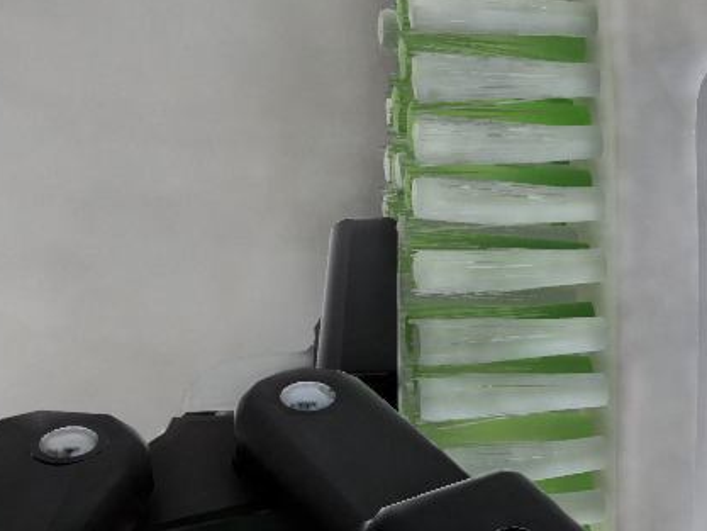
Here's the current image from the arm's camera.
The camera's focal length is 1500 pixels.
Question: What's the z-distance of the spot at (x=577, y=511) from the camera?
Answer: 5.9 in

Question: In this image, which is closer: the spot at (x=175, y=33) or the spot at (x=584, y=100)?
Answer: the spot at (x=584, y=100)

Question: The spot at (x=56, y=306) — depth?
Answer: 7.7 in

Question: What's the distance to the spot at (x=378, y=309) from the camera position?
Answer: 5.5 in

Question: Guess how far the spot at (x=255, y=504) is from the lens.
Answer: 4.6 in

Question: If I drew a straight line from the spot at (x=255, y=504) to the spot at (x=584, y=100), how long would it be?
Answer: 2.3 in

Question: Based on this photo, what's the distance between the spot at (x=175, y=33) and the spot at (x=56, y=306)?
Answer: 1.6 in

Question: Find the depth of the spot at (x=265, y=319).
Answer: 7.7 in

